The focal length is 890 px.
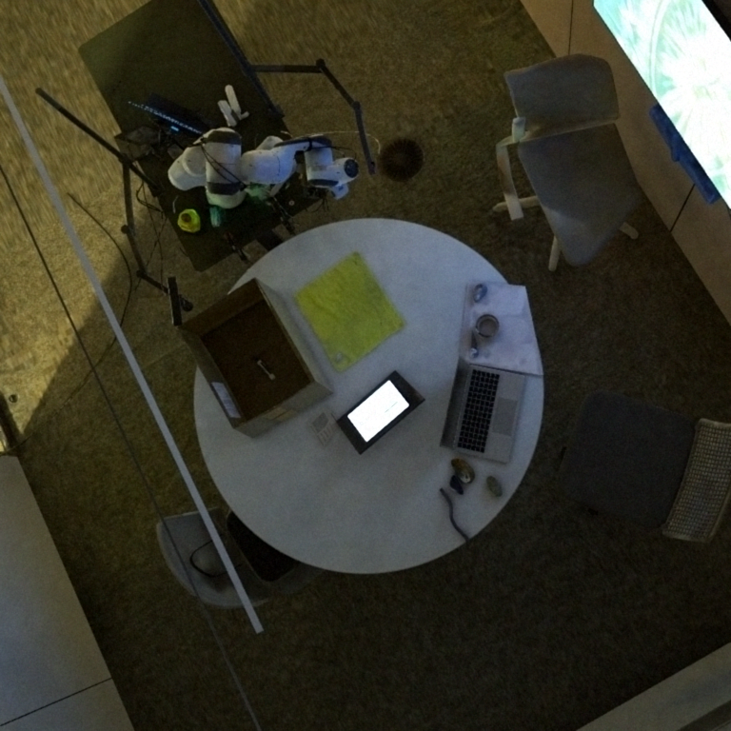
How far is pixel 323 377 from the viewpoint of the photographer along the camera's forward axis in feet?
11.137

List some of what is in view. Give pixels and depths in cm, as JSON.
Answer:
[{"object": "black tablet", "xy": [388, 406], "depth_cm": 330.5}, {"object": "laptop", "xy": [479, 430], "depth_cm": 328.8}, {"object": "chair", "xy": [667, 490], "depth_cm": 339.5}, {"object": "cardboard box", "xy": [251, 396], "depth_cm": 347.9}, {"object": "yellow-green cloth", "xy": [362, 321], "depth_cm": 344.5}]

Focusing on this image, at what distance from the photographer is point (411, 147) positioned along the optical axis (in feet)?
14.009

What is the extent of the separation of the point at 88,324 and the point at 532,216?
2.239 meters

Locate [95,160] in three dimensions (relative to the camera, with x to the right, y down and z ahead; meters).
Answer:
(-1.391, -1.057, 4.584)

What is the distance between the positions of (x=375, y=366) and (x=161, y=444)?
1.405 m

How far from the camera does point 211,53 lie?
3.684m

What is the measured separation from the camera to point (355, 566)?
10.875ft

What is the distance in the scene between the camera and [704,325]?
3.899m

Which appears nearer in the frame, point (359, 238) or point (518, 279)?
point (359, 238)

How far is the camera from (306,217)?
4.321 m

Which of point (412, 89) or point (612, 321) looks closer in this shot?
point (612, 321)

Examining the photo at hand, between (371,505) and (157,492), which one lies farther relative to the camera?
(157,492)

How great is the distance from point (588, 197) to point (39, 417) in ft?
9.271

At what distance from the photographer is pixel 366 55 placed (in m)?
4.382

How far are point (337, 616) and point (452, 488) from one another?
43.64 inches

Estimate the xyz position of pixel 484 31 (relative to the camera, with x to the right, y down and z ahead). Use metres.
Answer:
(0.571, -1.607, 4.284)

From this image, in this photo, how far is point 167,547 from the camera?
10.656 ft
